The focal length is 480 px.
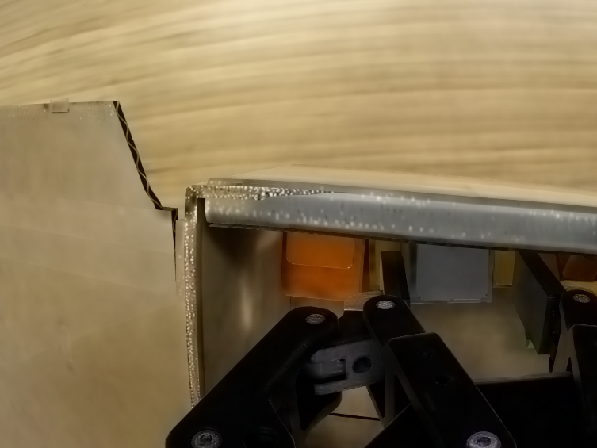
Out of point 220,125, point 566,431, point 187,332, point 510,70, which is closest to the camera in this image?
point 566,431

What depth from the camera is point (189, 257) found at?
4.35 inches

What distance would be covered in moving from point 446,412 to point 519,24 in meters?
0.17

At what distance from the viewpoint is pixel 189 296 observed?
112 millimetres

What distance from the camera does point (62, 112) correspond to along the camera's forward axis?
11.8 cm

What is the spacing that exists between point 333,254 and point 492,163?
0.08 metres

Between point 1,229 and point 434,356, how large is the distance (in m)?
0.14

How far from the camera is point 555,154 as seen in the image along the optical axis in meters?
0.19

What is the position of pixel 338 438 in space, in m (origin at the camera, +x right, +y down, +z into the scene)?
(0.018, 0.108, 0.225)

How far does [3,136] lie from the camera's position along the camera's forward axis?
0.13 meters

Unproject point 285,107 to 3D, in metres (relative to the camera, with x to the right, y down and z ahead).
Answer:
(-0.006, -0.051, 0.208)

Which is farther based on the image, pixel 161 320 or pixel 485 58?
pixel 485 58

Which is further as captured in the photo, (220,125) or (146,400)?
(220,125)

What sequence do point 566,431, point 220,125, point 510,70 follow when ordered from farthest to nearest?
point 220,125 > point 510,70 > point 566,431

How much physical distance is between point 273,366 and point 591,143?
17.0cm

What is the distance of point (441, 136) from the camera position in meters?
0.20

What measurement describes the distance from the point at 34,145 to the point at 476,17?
177mm

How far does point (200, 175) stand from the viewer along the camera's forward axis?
22.1 cm

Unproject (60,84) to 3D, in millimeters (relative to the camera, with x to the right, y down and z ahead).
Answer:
(-130, -73, 231)

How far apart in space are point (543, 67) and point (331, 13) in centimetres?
9.7

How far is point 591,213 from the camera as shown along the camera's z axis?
8.9 cm

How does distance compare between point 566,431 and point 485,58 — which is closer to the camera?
point 566,431

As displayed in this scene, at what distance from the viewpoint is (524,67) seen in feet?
0.60
